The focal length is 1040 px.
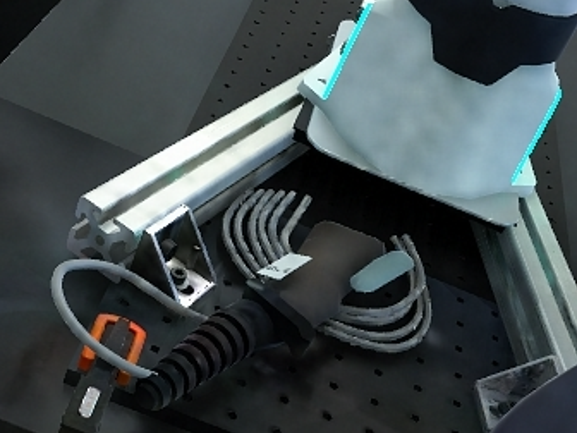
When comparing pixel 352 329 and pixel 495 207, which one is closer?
pixel 352 329

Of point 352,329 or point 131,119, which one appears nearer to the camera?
point 352,329

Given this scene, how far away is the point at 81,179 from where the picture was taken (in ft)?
2.208

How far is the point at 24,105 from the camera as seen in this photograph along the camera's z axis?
71.4 cm

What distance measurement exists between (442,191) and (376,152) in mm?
52

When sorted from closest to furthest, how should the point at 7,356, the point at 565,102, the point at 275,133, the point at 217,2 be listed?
the point at 7,356, the point at 275,133, the point at 217,2, the point at 565,102

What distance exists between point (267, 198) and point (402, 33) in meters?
0.140

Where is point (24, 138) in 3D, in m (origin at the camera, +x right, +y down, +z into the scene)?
(-0.174, -0.052, 0.686)

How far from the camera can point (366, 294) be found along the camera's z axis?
2.191ft

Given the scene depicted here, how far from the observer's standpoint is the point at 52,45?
2.586ft

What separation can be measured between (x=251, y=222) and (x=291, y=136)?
0.087 metres

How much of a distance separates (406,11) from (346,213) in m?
0.145

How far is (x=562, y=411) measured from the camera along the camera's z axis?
30.5cm

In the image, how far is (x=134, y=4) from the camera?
88.8 cm

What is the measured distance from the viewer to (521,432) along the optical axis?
30.7 centimetres

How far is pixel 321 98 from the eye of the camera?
0.741m

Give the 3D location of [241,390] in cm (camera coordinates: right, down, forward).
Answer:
(-2.6, 9.5, 56.0)
